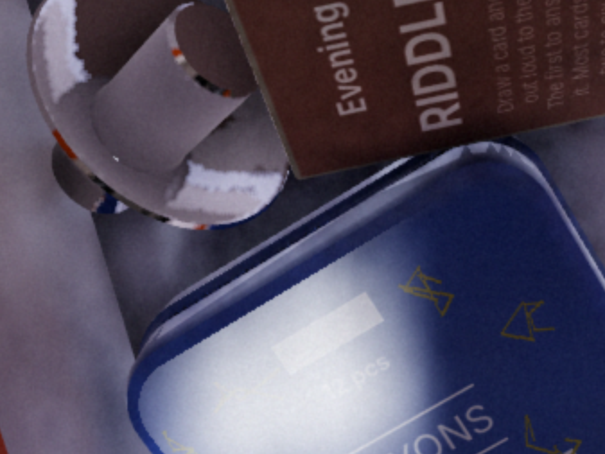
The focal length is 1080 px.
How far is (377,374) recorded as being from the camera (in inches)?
5.32

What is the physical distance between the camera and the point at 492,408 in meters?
0.14

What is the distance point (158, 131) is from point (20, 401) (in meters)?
0.04

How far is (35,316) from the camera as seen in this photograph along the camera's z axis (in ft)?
0.43

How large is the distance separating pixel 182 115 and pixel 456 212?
35mm

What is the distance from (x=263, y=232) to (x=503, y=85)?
0.155ft

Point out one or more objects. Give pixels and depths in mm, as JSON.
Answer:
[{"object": "shiny silver ornament", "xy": [153, 60], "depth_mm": 130}, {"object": "blue tin case", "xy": [383, 178], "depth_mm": 144}]

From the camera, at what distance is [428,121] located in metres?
0.13

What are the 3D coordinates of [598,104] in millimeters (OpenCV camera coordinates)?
(36, -15, 131)

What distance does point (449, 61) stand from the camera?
4.83 inches

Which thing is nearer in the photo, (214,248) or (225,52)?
(225,52)

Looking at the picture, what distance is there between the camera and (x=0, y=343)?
0.12 m

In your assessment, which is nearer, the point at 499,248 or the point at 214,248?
the point at 499,248

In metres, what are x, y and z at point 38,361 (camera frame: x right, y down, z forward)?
(-0.031, 0.016, 0.131)

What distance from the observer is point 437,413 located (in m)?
0.14

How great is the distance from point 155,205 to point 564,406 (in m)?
0.06

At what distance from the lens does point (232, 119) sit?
0.496 ft

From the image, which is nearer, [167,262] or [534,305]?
[534,305]
